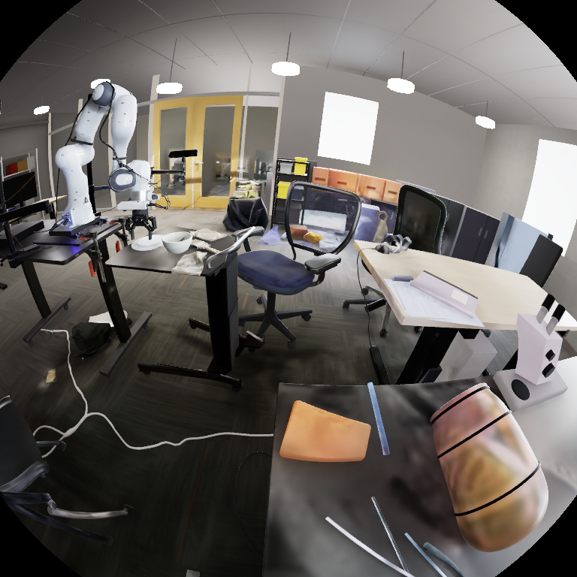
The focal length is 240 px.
Estimate the distance that separates the barrel-shaped container at (476,427) and the white bowl at (179,246).
Answer:
107.3 cm
Depth estimate for the white bowl at (179,246), please.
Answer:
89.3 cm
Estimate the distance between the camera and the barrel-shaped container at (476,427).
Answer:
32.2 cm
Compute the depth of the office chair at (321,225) in camera coordinates.
Answer:
152.8 cm
From where this photo was taken, how far away is the surface at (135,186)?
Answer:
79.5 cm
Can you tell how far the crumpled beige cloth at (192,265) is from the camera?
Answer:
84.6 cm
Range to the surface at (483,481)?
Answer:
24.2 cm
